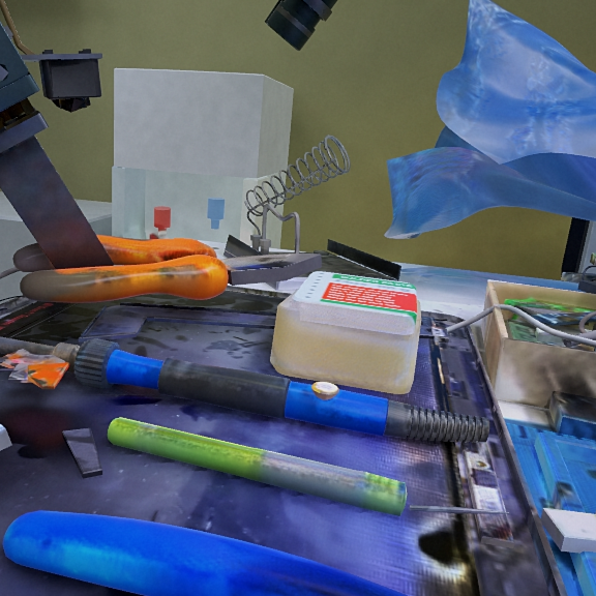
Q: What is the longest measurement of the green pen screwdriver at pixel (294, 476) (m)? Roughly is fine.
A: Around 0.09 metres.
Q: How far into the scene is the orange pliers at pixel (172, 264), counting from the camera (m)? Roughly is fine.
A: Around 0.27 metres.
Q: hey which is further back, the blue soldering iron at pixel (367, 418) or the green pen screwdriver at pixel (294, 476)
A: The blue soldering iron.
